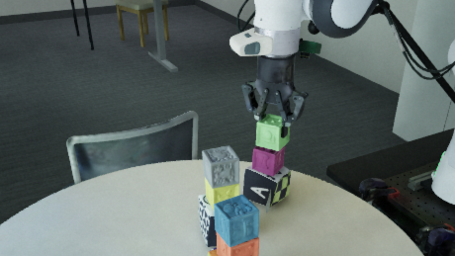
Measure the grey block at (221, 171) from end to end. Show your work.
Physical size ≈ 7.5 cm
Opposite edges: (218, 147), (224, 185)
Apparent size = √((224 − 218)² + (185 − 147)²) = 38 px
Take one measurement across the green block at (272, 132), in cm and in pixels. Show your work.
Physical size ≈ 7.7 cm
Opposite edges: (270, 149), (275, 114)
Apparent size = √((275 − 270)² + (149 − 114)²) = 35 px
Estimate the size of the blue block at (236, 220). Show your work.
Physical size ≈ 7.4 cm
Opposite edges: (229, 198), (244, 241)
Apparent size = √((244 − 229)² + (241 − 198)²) = 46 px
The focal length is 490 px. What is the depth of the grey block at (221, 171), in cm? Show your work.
Distance from the camera = focal length × physical size ÷ apparent size = 490 × 7.5 ÷ 38 = 96.7 cm
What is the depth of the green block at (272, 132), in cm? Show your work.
Distance from the camera = focal length × physical size ÷ apparent size = 490 × 7.7 ÷ 35 = 107.8 cm
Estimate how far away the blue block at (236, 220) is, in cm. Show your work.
Distance from the camera = focal length × physical size ÷ apparent size = 490 × 7.4 ÷ 46 = 78.8 cm
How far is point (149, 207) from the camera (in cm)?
109.6
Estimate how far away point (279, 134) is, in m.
1.009
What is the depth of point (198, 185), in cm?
117.7
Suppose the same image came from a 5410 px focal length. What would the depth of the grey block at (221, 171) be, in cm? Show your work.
Distance from the camera = focal length × physical size ÷ apparent size = 5410 × 7.5 ÷ 38 = 1067.8 cm
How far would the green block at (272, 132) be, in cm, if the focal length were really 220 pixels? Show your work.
Distance from the camera = focal length × physical size ÷ apparent size = 220 × 7.7 ÷ 35 = 48.4 cm
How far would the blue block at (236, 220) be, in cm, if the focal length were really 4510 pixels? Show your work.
Distance from the camera = focal length × physical size ÷ apparent size = 4510 × 7.4 ÷ 46 = 725.5 cm
